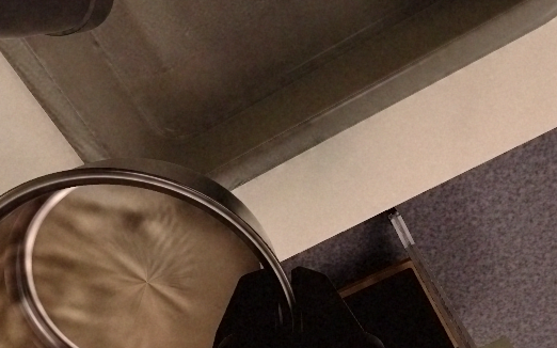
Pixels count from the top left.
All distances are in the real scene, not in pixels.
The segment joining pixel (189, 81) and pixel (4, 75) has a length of 9cm.
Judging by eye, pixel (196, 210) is 15cm from the camera.
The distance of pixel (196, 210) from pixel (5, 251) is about 6cm.
